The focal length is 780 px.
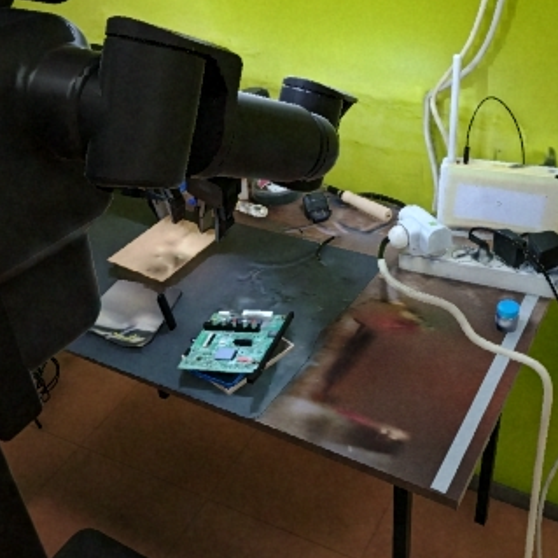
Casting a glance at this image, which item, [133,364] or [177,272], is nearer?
[133,364]

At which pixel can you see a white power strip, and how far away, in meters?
[457, 270], 1.275 meters

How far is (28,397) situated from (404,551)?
74.3 centimetres

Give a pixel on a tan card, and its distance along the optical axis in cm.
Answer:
(177,244), 136.6 cm

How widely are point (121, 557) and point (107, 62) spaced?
116.6cm

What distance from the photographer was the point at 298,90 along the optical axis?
892mm

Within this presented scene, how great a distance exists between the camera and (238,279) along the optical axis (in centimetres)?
133.4

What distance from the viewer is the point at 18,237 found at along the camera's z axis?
71.5 cm

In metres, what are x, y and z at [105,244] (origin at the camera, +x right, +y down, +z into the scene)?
(-0.321, -0.066, 1.451)

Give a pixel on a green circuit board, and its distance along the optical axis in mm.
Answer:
(238, 350), 1142 mm

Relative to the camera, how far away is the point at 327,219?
57.47 inches

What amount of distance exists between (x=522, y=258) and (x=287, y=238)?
0.417 metres

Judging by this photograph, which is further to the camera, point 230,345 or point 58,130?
point 230,345

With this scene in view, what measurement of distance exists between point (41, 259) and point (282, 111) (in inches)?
11.25

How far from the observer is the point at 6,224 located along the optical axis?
0.699 meters

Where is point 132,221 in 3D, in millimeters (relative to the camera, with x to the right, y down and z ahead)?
(-283, -112, 1508)

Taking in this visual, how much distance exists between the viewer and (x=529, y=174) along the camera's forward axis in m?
1.263

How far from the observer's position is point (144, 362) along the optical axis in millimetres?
1184

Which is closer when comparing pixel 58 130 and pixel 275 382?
pixel 58 130

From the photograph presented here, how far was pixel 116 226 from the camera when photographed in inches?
58.94
